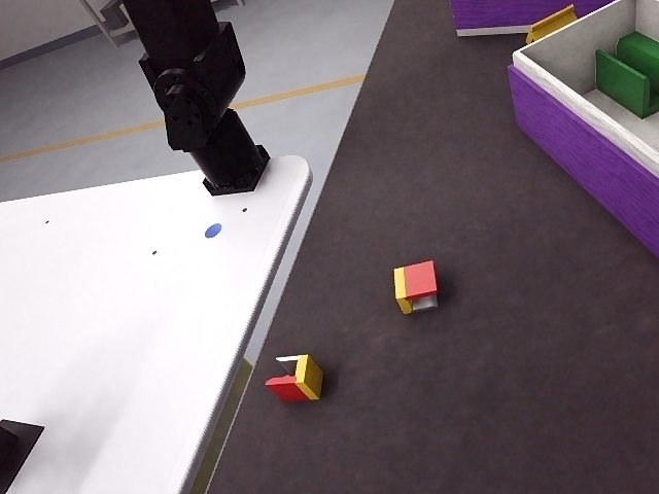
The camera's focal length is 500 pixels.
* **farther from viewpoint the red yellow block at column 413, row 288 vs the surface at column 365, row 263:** the surface at column 365, row 263
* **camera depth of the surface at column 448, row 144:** 451 mm
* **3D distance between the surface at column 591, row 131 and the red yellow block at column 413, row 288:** 149 mm
